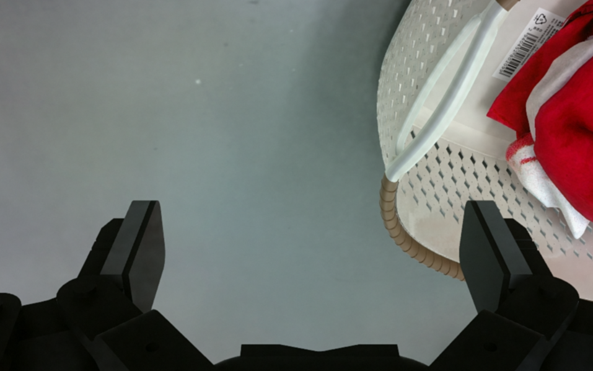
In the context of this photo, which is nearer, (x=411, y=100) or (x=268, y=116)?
(x=411, y=100)

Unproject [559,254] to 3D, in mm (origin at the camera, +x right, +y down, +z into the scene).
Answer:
(202, 53, 506)

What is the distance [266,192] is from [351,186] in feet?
0.25

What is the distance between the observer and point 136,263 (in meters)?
0.16

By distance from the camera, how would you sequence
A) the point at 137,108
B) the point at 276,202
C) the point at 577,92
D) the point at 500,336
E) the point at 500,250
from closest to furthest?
the point at 500,336 < the point at 500,250 < the point at 577,92 < the point at 137,108 < the point at 276,202

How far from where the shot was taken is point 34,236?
593mm

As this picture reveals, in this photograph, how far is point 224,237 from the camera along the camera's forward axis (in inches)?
24.08

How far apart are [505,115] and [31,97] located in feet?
1.21

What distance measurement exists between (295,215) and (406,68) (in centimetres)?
21.7

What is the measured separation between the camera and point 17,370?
0.14 metres

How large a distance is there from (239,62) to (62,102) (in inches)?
5.57

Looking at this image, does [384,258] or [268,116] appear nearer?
[268,116]

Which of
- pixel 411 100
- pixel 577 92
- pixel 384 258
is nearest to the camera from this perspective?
pixel 411 100

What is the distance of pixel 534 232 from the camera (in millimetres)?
516

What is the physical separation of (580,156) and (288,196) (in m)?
0.24

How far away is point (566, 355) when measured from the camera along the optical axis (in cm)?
14.2

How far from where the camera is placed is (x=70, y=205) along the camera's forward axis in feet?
1.88

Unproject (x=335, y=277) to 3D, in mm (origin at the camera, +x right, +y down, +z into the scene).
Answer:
(39, 91, 657)

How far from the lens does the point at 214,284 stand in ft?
2.13

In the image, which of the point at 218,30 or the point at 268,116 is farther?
the point at 268,116

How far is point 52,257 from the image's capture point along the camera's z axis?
610 mm

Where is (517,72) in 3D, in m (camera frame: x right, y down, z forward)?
(0.169, -0.086, 0.502)

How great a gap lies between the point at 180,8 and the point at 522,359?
1.336 ft
